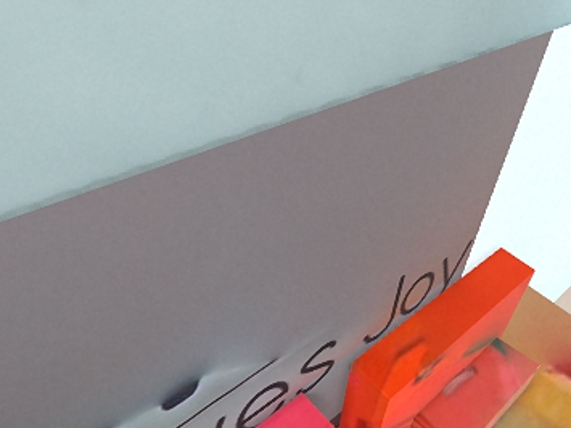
Query: Estimate the distance that separates the orange-red box at column 428, row 333 and pixel column 480, row 398.
Result: About 0.288 m
Query: In this image, is pixel column 520, row 283 over 2 m away from the camera? Write 1 for yes and 0 for no.
Result: 0
Query: Depth reading at pixel column 462, row 283?
Result: About 1.067 m
Query: Which one is deeper in the image, pixel column 570, row 319 or the orange-red box at column 428, row 333?
Result: Pixel column 570, row 319
Query: Camera-to-pixel column 480, row 398 range?
Result: About 1.096 m
